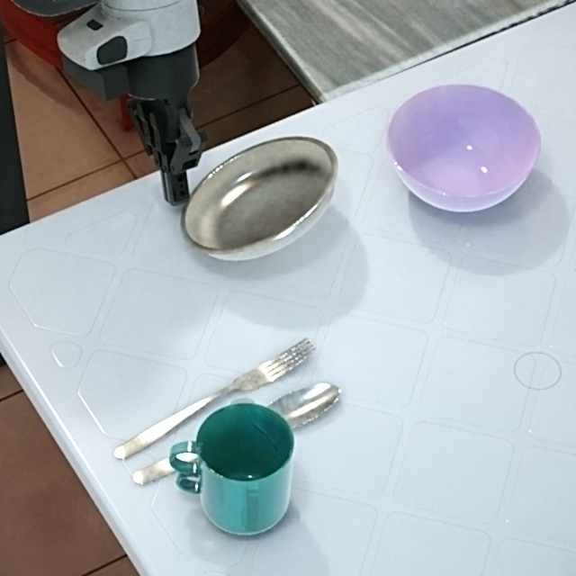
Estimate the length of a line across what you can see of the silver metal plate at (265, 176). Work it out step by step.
Real size: about 16.7 cm
Edge pixels: (182, 238), (338, 161)
Size in pixels = sqrt((338 - 182)^2 + (238 - 161)^2) = 174 px
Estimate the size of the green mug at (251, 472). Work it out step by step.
Real size: about 11.1 cm
Edge pixels: (201, 423), (287, 508)
Size in pixels = sqrt((287 - 201)^2 + (508 - 423)^2) = 121 px
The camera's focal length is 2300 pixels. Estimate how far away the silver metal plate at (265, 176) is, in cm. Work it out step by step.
Distance from the camera = focal length * real size / size in pixels = 2300 * 16.7 / 174 = 220.7 cm
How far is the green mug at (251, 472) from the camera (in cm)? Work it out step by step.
Distance from the camera = focal length * real size / size in pixels = 2300 * 11.1 / 121 = 211.0 cm
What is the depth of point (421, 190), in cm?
221.2
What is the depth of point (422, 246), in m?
2.244
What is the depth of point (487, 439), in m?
2.098
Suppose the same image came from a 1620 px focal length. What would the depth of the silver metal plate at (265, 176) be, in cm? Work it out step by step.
Distance from the camera = focal length * real size / size in pixels = 1620 * 16.7 / 174 = 155.5 cm
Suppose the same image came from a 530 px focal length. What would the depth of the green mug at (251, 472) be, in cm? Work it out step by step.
Distance from the camera = focal length * real size / size in pixels = 530 * 11.1 / 121 = 48.6 cm
